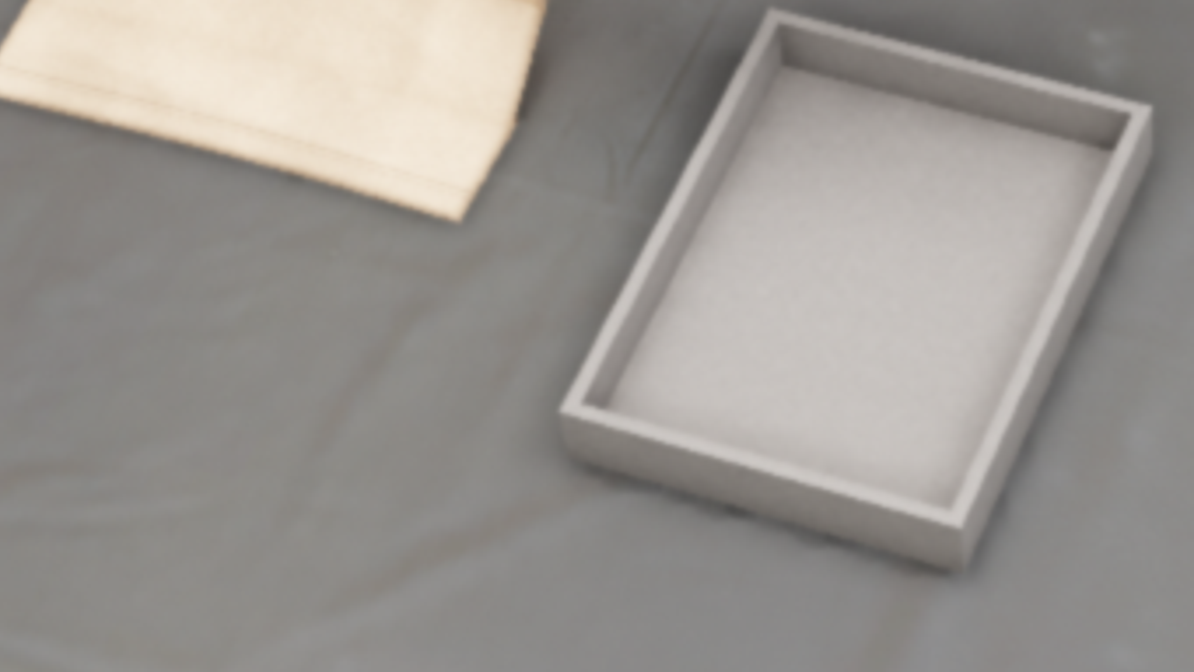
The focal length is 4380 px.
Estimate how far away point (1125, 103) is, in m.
2.259
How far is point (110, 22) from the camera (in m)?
2.398
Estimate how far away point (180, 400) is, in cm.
225.0
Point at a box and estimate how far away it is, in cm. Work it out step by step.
Pixel: (873, 316)
Edges: (672, 197), (1053, 369)
Size in pixels = √((1053 - 672)² + (369 - 197)²) = 418 px
True size ≈ 22.0 cm
Depth = focal length · true size / size in pixels = 4380 · 22.0 / 418 = 230.5 cm
